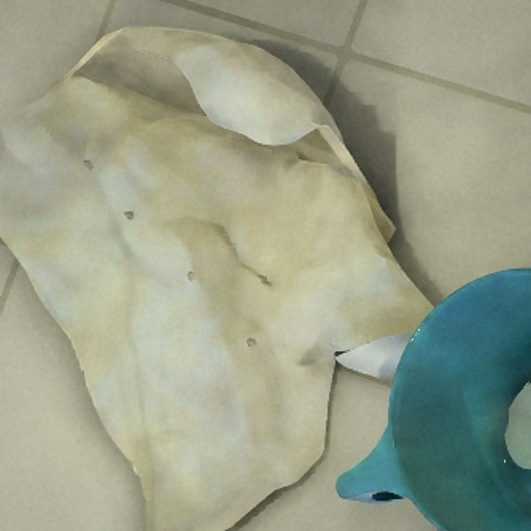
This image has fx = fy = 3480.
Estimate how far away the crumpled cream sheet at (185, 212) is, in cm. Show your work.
Physical size ~ 18.9 cm
Endpoints: (101, 37), (308, 468)
Apparent size = sqrt((308 - 101)**2 + (468 - 37)**2) = 478 px
Distance from the camera = focal length * physical size / apparent size = 3480 * 18.9 / 478 = 137.6 cm
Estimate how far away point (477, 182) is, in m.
1.278
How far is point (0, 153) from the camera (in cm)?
134.8
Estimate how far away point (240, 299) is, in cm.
129.9
